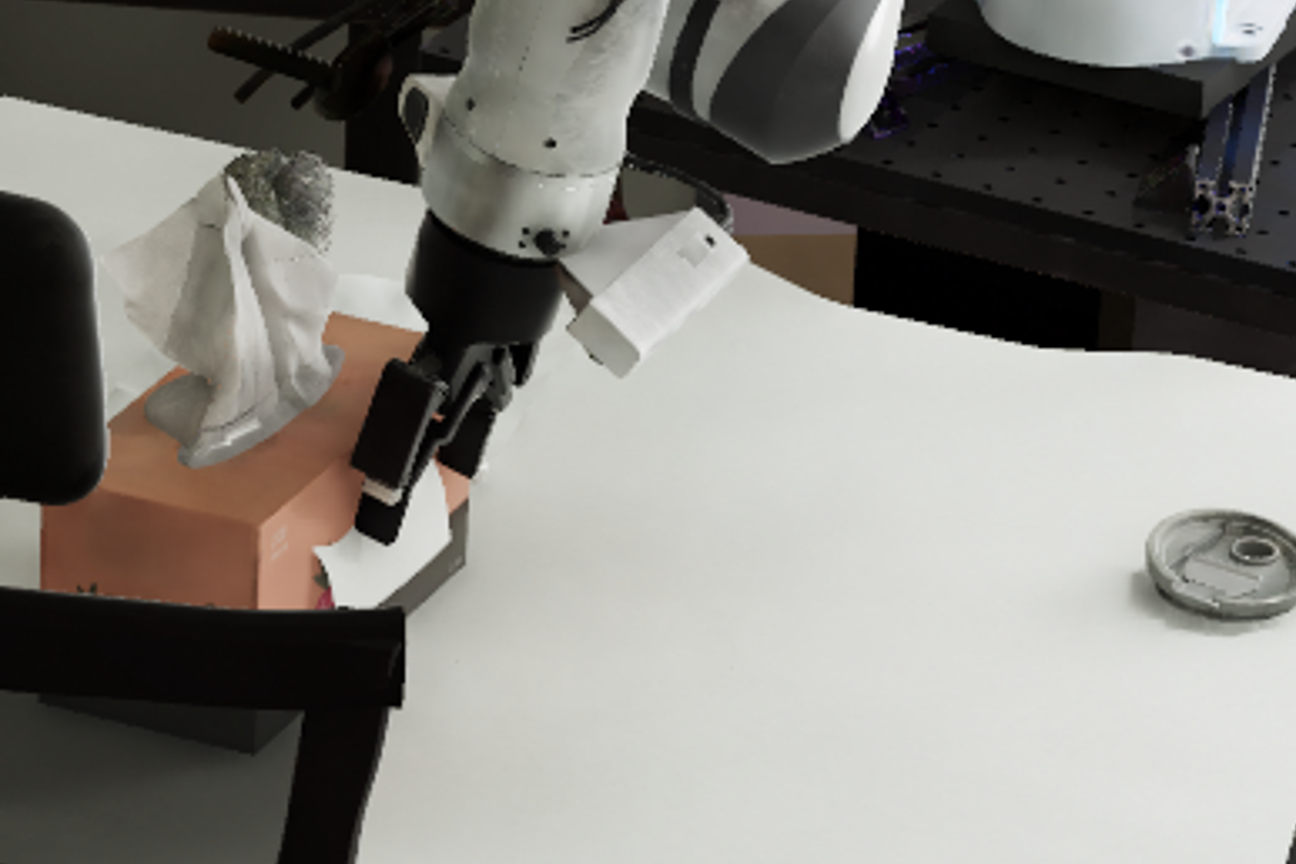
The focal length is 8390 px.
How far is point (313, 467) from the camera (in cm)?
399.2
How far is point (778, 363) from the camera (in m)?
4.43
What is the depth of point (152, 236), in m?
4.04
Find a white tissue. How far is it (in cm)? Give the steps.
Pixel: (286, 306)
Edges: (158, 224), (274, 391)
Size in the image = √((274 - 158)² + (391 - 224)²) = 203 px
Actual size ≈ 9.8 cm
Depth = focal length · actual size / size in the image = 8390 · 9.8 / 203 = 405.0 cm
